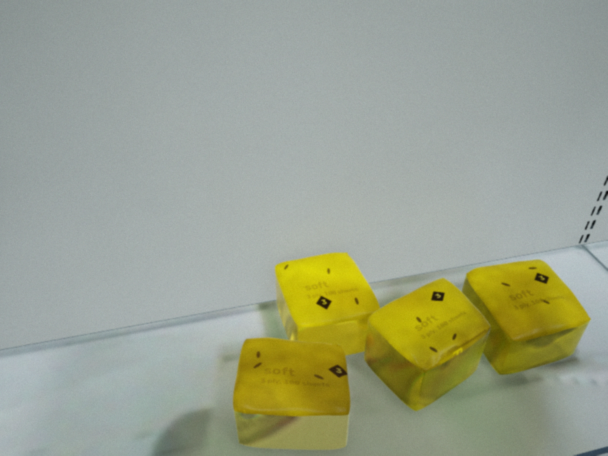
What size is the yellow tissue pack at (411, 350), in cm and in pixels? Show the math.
Actual size ≈ 12.7 cm
Opposite edges: (378, 376), (473, 305)
Size in pixels = sqrt((473 - 378)^2 + (376 - 305)^2) = 119 px
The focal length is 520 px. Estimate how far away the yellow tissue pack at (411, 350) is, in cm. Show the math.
Distance from the camera = focal length * actual size / size in pixels = 520 * 12.7 / 119 = 55.5 cm
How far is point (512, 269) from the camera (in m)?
0.607
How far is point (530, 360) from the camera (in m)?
0.562
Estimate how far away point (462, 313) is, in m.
0.539
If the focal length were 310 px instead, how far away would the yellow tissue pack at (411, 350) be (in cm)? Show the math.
Distance from the camera = focal length * actual size / size in pixels = 310 * 12.7 / 119 = 33.1 cm
